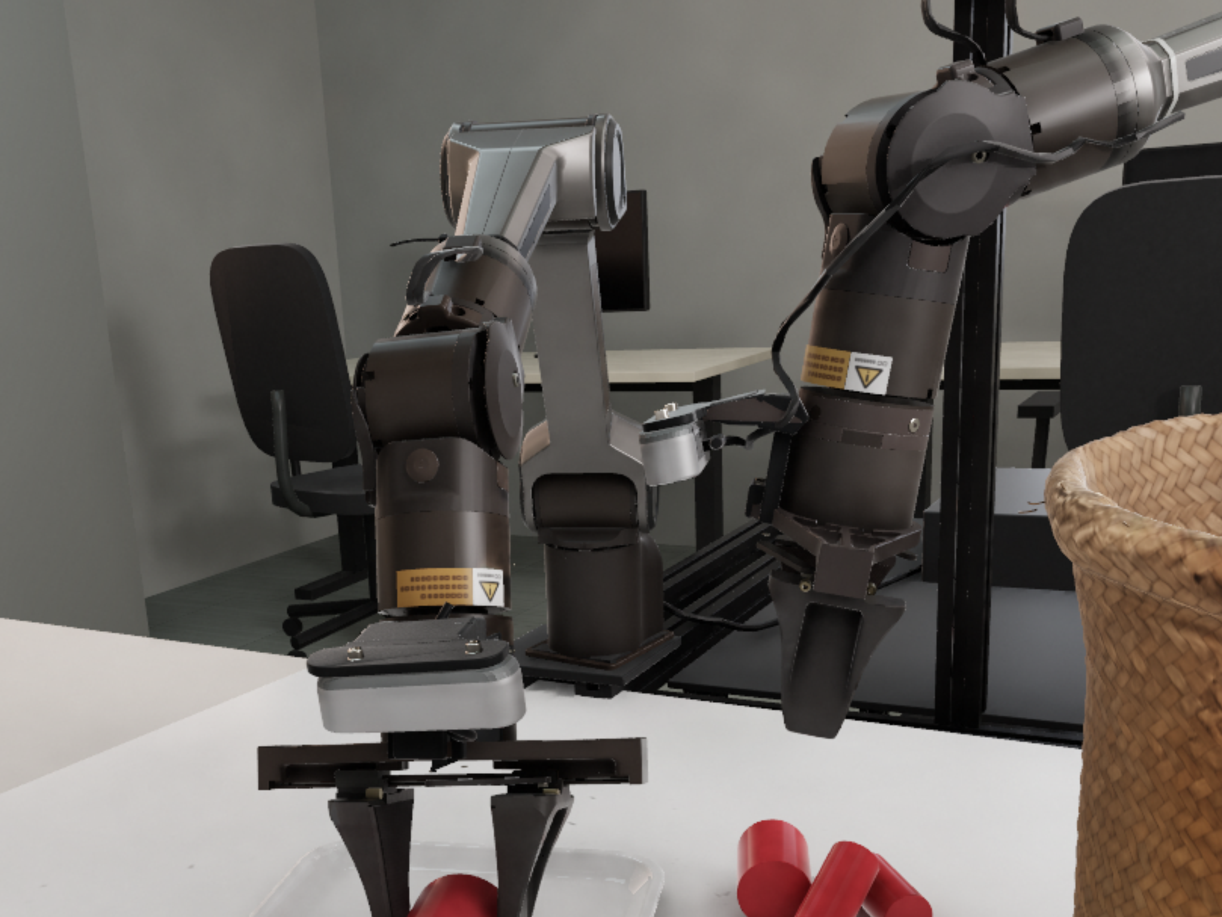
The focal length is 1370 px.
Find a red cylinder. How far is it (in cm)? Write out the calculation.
Position in the image: (774, 852)
Opposite edges: (737, 873), (810, 873)
Span in the image = 810 - 737 = 73 px
Actual span ~ 3.4 cm
Distance from the camera = focal length * actual span / span in the image = 1370 * 3.4 / 73 = 63.8 cm
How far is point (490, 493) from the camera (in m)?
0.57
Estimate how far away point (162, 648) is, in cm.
121.7
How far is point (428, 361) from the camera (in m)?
0.56
